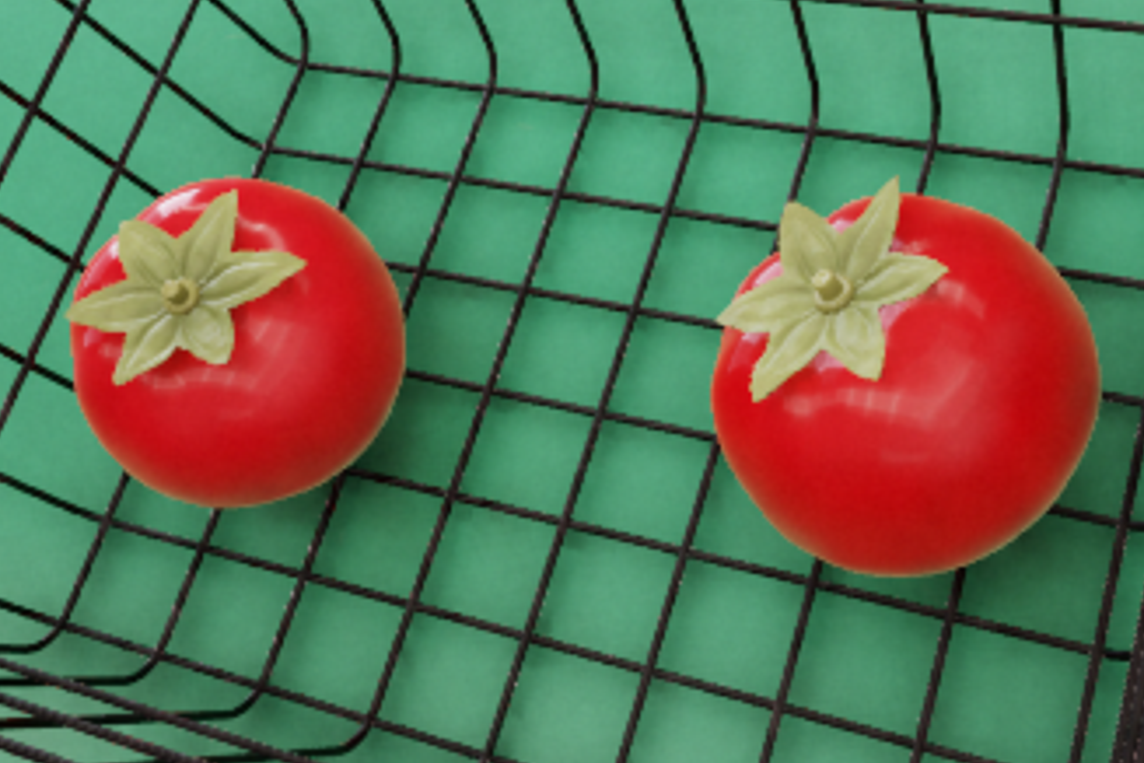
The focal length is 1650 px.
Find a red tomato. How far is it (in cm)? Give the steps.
Position in the image: (949, 397)
Endpoints: (801, 549), (1002, 220)
Apparent size = sqrt((1002 - 801)**2 + (549 - 220)**2) = 386 px
Actual size ~ 6.9 cm
Depth = focal length * actual size / apparent size = 1650 * 6.9 / 386 = 29.5 cm
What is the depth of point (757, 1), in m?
0.399
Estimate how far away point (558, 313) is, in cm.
37.8
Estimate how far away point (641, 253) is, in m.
0.378
